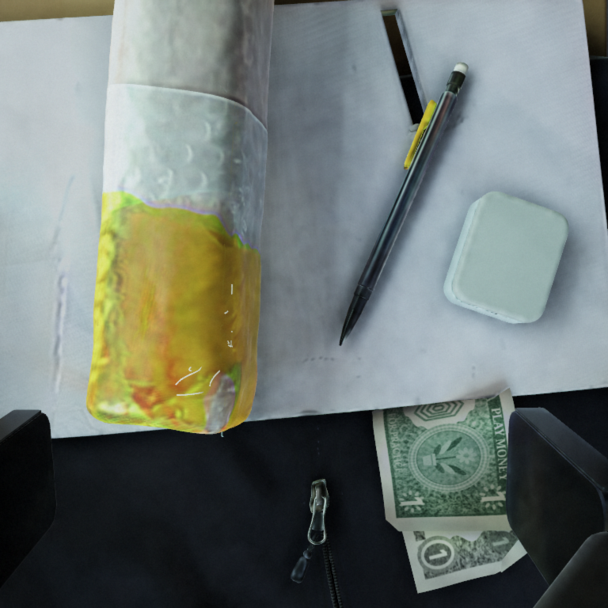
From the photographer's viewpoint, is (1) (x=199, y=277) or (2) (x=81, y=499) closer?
(1) (x=199, y=277)

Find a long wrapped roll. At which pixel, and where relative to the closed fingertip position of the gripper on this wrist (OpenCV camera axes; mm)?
(199,121), offset (-35, -96, 106)

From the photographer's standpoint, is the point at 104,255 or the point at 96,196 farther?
the point at 96,196

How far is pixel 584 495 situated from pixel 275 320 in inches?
8.68

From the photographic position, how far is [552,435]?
0.327 ft

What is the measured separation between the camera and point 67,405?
0.293 meters

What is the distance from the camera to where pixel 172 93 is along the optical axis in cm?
23.8

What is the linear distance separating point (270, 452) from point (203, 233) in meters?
0.123

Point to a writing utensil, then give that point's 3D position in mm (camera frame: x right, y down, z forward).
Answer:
[423,159], at (56, -68, 297)

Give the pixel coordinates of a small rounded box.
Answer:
(494, 274)

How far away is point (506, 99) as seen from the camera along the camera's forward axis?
30.8 cm

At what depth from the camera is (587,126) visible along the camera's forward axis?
1.014 ft

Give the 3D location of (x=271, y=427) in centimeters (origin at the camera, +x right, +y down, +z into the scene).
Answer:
(-1.6, 5.9, 30.5)

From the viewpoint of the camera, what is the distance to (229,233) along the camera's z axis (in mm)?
242

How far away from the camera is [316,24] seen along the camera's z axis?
1.005 ft

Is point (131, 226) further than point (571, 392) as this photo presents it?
No

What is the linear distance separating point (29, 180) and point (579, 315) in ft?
0.882

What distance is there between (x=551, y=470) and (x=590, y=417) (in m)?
0.245

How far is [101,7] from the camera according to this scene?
324 mm

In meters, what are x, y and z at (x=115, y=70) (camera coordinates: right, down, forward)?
(-0.073, -0.090, 0.245)
